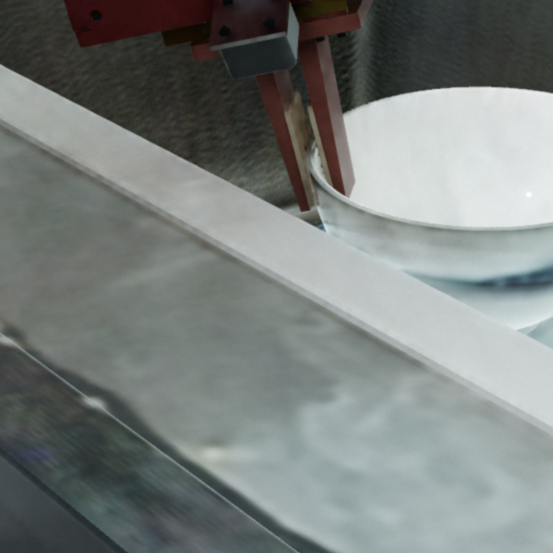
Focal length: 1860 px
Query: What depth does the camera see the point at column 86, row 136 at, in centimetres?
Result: 48.8
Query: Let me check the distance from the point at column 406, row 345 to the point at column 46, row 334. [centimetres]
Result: 7.5
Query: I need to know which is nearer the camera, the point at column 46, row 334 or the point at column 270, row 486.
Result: point at column 270, row 486
